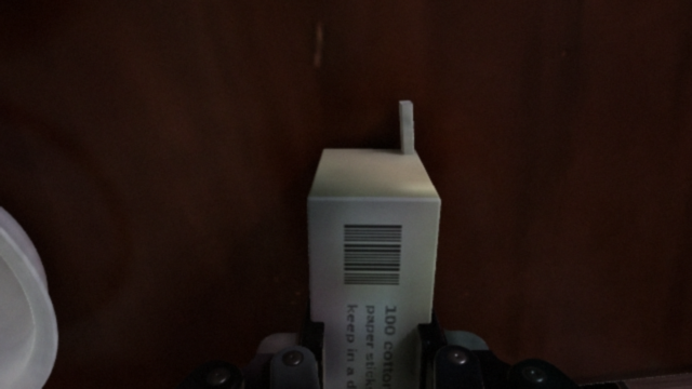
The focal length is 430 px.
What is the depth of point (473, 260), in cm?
19.3
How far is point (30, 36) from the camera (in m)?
0.15
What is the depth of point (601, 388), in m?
0.47
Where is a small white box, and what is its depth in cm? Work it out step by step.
Pixel: (354, 268)
Edges: (308, 244), (436, 244)
Size in pixels = 436 - 308 = 128 px
True size ≈ 3.6 cm
Distance = focal length * true size / size in pixels = 430 * 3.6 / 128 = 12.1 cm
